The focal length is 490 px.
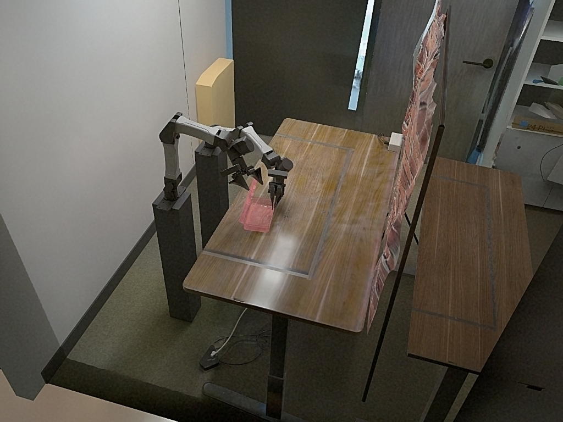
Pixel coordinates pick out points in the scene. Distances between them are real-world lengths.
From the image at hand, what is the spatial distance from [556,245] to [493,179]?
147.7 cm

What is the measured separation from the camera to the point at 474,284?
2.10 meters

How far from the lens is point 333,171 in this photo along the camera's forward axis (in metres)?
2.64

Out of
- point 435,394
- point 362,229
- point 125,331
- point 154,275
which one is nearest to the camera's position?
point 435,394

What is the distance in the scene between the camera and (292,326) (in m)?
2.91

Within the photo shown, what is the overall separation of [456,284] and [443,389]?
1.430ft

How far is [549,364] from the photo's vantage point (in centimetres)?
165.2

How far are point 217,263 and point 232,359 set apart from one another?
34.58 inches

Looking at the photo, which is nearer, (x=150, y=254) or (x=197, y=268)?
(x=197, y=268)

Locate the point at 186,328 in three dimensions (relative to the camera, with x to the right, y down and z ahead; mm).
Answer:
(-558, 687, 2865)

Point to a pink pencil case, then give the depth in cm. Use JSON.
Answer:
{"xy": [260, 206], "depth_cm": 238.8}

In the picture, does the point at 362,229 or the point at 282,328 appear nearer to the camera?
the point at 282,328

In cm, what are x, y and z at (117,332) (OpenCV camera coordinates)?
(-94.3, 70.2, 282.1)

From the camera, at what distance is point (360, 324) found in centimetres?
186.3

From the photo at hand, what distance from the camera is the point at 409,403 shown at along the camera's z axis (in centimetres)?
256.2

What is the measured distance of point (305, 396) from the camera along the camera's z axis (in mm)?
2565

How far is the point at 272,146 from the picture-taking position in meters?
2.81

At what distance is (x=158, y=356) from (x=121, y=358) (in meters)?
0.20
